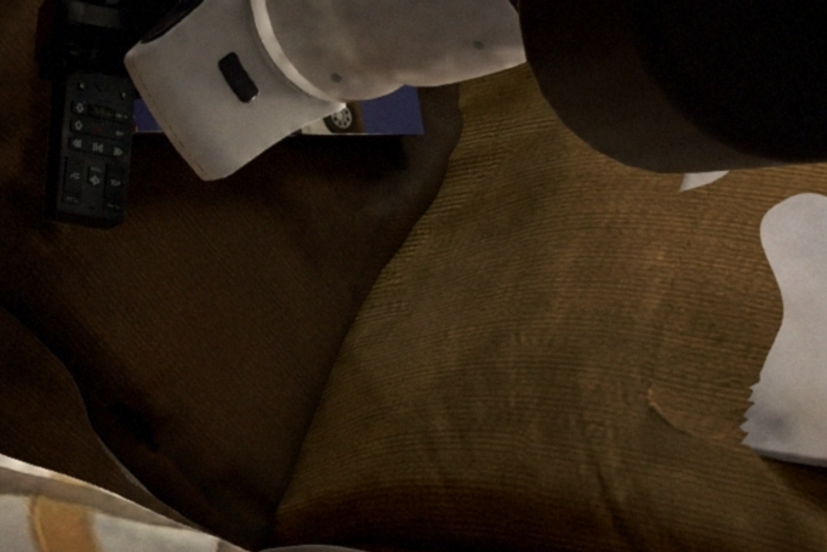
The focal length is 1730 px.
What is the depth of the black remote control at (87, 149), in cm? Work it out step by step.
Physical size: about 4.5 cm
Edges: (47, 147), (130, 153)
Size in pixels = sqrt((130 - 47)^2 + (153 - 147)^2) = 83 px
Depth = focal length * physical size / size in pixels = 1730 * 4.5 / 83 = 93.8 cm
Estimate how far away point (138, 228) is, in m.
0.986
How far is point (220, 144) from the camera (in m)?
0.710
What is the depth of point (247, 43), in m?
0.705
